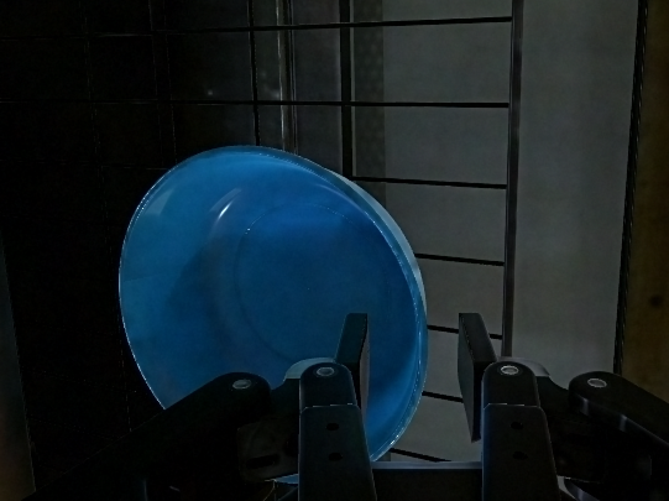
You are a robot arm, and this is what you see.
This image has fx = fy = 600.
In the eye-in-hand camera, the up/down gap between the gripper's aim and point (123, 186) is 1.9 centimetres up.
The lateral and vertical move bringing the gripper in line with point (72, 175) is 20.4 centimetres to the left and 2.3 centimetres up.
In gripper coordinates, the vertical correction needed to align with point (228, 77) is 8.2 centimetres up.
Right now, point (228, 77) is 19.7 centimetres from the gripper tips.
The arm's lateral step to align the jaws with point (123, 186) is 16.8 centimetres to the left.
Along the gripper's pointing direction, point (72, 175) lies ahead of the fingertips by 19.0 centimetres.
